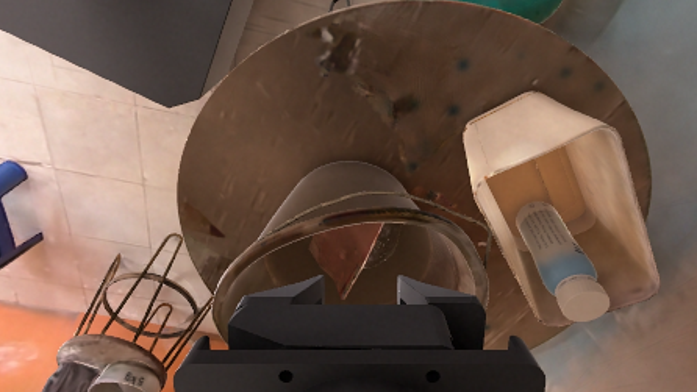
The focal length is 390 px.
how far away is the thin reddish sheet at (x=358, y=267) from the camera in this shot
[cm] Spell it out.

forty-four centimetres

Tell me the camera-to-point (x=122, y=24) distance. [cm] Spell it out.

eighty-eight centimetres

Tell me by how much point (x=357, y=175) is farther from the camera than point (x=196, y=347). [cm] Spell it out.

twenty-nine centimetres

